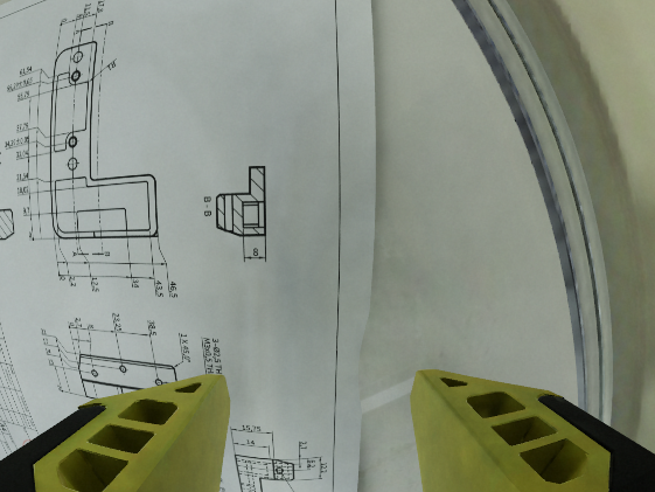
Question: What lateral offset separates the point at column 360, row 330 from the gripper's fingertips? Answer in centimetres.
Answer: 1.4 centimetres to the right

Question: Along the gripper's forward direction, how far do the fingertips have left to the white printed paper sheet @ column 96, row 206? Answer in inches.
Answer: Around 1.2 inches

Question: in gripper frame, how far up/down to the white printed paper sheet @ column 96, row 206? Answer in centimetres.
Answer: 4.4 centimetres up

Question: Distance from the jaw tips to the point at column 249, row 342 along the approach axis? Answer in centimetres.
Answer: Around 1.9 centimetres

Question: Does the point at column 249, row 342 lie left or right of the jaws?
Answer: Left

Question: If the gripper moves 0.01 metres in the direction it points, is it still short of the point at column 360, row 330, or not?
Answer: Yes

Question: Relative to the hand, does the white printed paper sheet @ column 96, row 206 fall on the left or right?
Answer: Left

